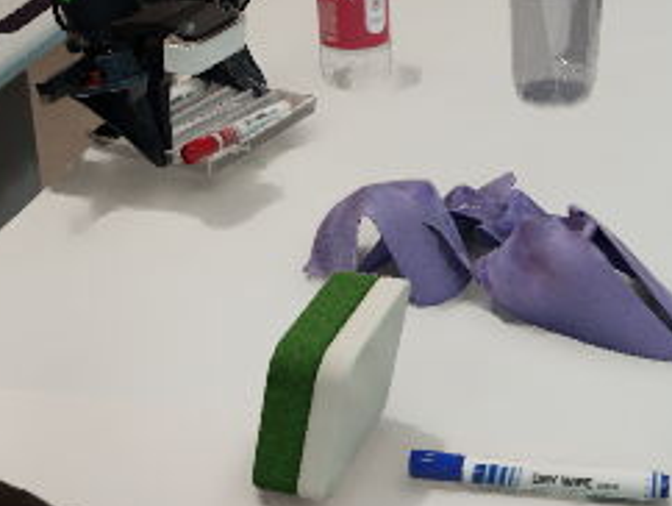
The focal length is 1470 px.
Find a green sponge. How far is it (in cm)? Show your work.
Position in the image: (292, 451)
Edge pixels: (304, 497), (351, 272)
Apparent size = sqrt((351 - 304)^2 + (497 - 272)^2) = 230 px
Actual size: about 12.1 cm
Distance from the camera = focal length * actual size / apparent size = 1470 * 12.1 / 230 = 77.3 cm
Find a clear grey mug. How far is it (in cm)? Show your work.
Position in the image: (545, 1)
Edge pixels: (510, 36), (599, 36)
Apparent size = 599 - 510 = 89 px
Actual size: about 7.3 cm
Distance from the camera = focal length * actual size / apparent size = 1470 * 7.3 / 89 = 120.6 cm
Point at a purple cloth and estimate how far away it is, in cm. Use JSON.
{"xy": [587, 296], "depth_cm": 89.7}
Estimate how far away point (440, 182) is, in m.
1.121
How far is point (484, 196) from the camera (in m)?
1.041
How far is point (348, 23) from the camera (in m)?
1.260
